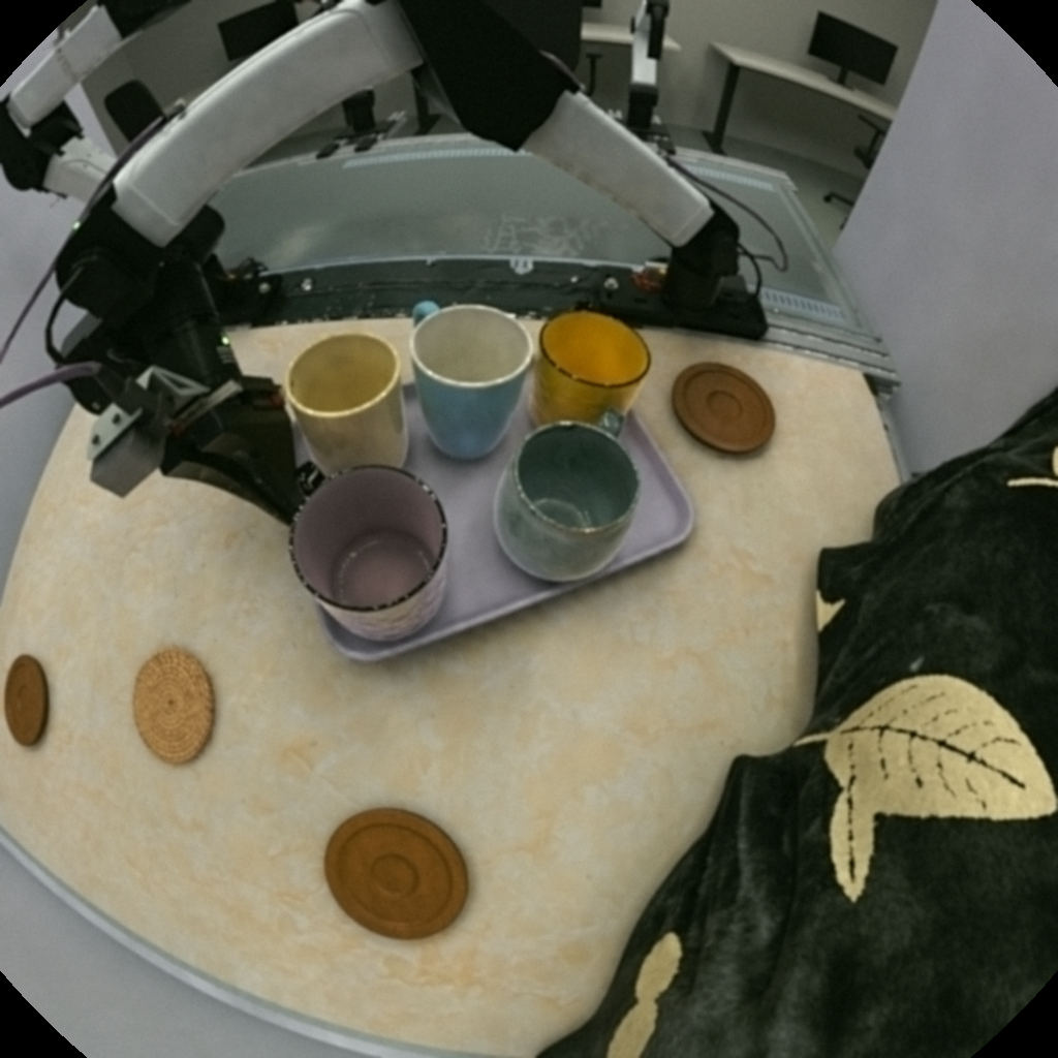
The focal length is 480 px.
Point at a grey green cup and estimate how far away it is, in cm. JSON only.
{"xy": [560, 503], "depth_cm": 37.2}
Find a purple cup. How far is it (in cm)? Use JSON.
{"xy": [398, 541], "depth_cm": 33.6}
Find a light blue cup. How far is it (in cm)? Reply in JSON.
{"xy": [484, 362], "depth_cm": 36.4}
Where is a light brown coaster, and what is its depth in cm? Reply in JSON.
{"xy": [168, 708], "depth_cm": 31.8}
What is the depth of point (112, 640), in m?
0.34
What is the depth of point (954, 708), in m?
0.14
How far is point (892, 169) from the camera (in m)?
0.39
